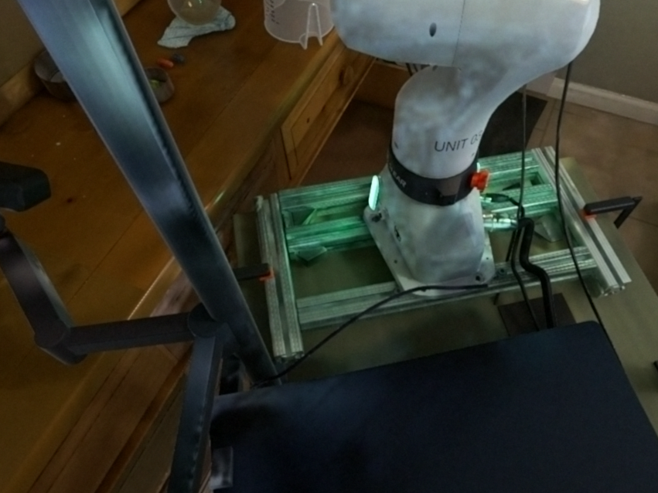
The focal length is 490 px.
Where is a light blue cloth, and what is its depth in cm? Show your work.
Pixel: (179, 28)
Endpoints: (164, 34), (234, 19)
Apparent span = sqrt((234 - 164)^2 + (34 - 19)^2) = 72 px
Physical span ≈ 13.0 cm
Distance from the camera = focal length * physical span / apparent span = 490 * 13.0 / 72 = 88.5 cm
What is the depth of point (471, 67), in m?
0.482
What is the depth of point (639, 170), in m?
1.862
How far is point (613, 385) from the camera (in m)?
0.479
